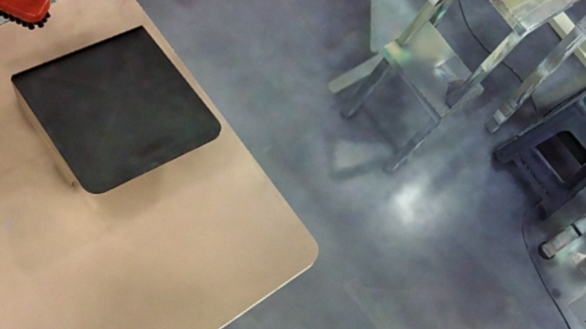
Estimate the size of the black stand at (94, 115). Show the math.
True size ≈ 21.8 cm
Edges: (44, 140), (181, 74)
Size in the image = √((181 − 44)² + (140 − 74)²) = 152 px
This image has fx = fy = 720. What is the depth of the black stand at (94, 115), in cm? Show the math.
Distance from the camera = focal length × true size ÷ size in the image = 720 × 21.8 ÷ 152 = 103.3 cm
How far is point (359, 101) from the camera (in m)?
2.248
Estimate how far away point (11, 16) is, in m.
1.010
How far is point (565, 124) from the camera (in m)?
2.124
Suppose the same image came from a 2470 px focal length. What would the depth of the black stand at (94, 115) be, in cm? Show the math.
Distance from the camera = focal length × true size ÷ size in the image = 2470 × 21.8 ÷ 152 = 354.2 cm
